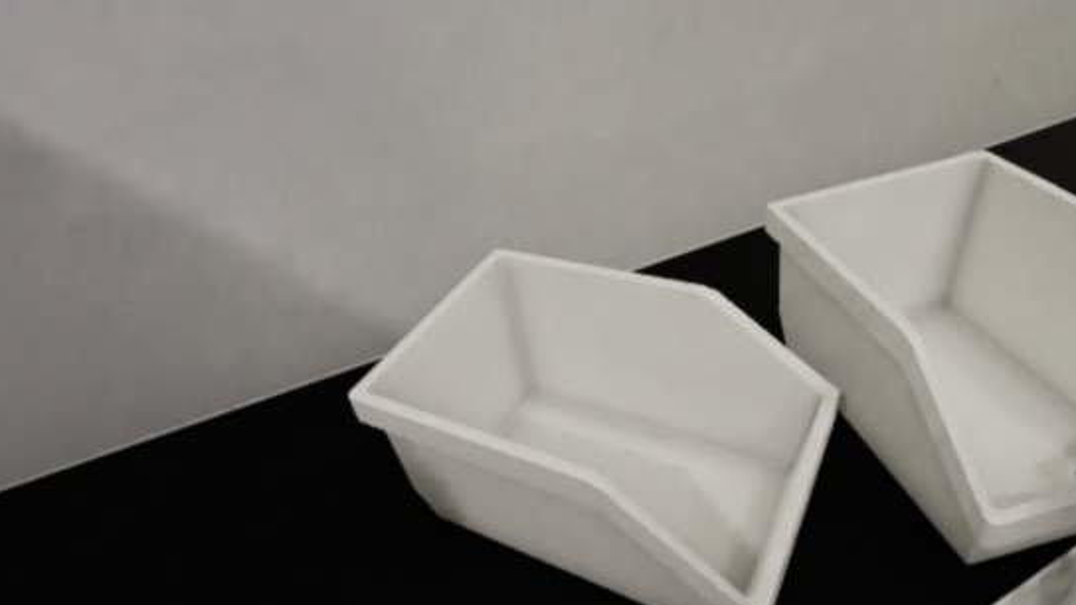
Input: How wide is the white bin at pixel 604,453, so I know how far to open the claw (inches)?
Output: 9.0 inches
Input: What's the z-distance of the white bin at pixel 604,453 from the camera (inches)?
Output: 17.7 inches
